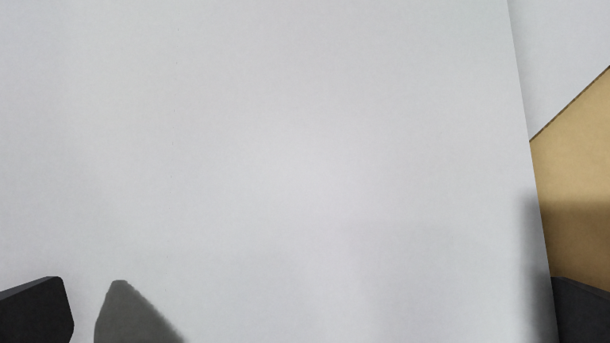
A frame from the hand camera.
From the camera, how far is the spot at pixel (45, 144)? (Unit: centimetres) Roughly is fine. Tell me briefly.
The range from the camera to the spot at pixel (45, 144) is 11 cm.
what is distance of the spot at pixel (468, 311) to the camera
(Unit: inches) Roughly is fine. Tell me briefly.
In camera coordinates, the spot at pixel (468, 311) has a depth of 3 in.
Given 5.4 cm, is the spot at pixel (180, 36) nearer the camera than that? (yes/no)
no
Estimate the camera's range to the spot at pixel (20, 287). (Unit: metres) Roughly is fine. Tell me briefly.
The depth of the spot at pixel (20, 287) is 0.07 m.
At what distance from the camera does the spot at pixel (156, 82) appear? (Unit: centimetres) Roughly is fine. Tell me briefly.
Relative to the camera, the spot at pixel (156, 82) sits at a depth of 11 cm.
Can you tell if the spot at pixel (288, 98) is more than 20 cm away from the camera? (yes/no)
no
